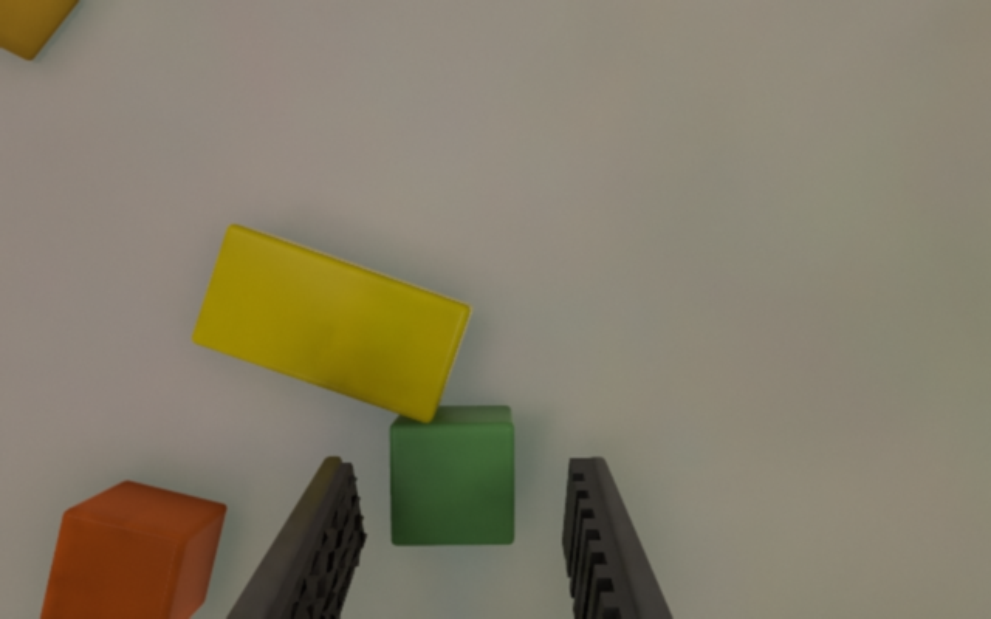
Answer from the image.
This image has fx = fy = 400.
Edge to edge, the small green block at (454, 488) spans 2.8 centimeters.
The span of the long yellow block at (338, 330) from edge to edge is 2.9 centimeters.
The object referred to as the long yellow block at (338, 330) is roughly 5.8 centimeters long.
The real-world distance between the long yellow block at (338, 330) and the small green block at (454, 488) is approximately 4.5 centimeters.
